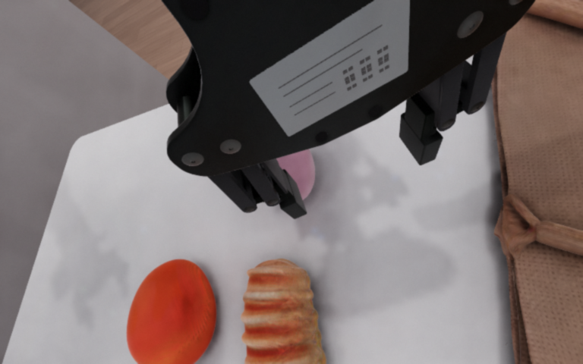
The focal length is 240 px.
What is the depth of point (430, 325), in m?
0.165
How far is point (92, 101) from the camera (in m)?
0.866
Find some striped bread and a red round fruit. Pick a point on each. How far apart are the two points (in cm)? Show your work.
Striped bread: at (278, 325), depth ≈ 17.0 cm
Red round fruit: at (186, 305), depth ≈ 21.4 cm
Offset across the image ≈ 8.5 cm
Depth offset = 21.4 - 17.0 = 4.4 cm
Total distance = √(offset across the image² + depth offset²) = √(8.5² + 4.4²) = 9.6 cm
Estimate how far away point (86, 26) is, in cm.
88.2
